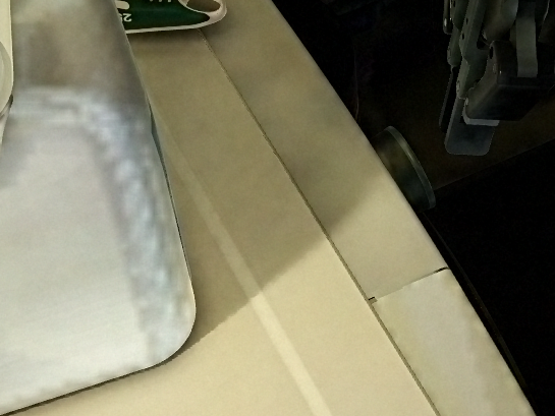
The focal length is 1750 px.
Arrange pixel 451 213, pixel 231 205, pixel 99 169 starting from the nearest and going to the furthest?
pixel 99 169, pixel 231 205, pixel 451 213

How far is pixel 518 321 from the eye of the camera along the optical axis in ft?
6.713

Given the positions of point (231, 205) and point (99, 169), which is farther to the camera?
point (231, 205)

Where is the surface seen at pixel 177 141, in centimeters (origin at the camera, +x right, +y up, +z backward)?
(-5.2, 3.5, -91.2)

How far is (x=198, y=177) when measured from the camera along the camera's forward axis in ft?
2.939

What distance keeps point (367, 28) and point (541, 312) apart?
0.430m

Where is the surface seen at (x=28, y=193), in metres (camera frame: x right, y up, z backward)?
(-0.103, 0.006, -0.716)

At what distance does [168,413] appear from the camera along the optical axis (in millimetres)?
811

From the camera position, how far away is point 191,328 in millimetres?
834

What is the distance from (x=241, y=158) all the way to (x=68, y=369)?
159 mm

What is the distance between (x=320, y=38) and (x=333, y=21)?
0.020 m

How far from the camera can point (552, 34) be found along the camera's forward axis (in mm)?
2333

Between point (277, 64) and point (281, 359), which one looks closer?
point (281, 359)

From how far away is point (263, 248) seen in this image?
0.863m

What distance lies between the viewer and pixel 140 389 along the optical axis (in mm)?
821

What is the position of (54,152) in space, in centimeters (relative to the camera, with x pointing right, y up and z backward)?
(-9.0, 2.3, -70.4)

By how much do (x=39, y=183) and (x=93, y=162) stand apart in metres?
0.024

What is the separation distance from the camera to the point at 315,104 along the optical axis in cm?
92.0

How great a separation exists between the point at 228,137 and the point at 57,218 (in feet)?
0.645

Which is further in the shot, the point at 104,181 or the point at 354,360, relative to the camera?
the point at 354,360

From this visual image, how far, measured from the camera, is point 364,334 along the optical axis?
0.825 m

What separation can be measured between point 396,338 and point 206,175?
0.466ft

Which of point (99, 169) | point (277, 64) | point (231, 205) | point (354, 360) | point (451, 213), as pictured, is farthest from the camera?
point (451, 213)
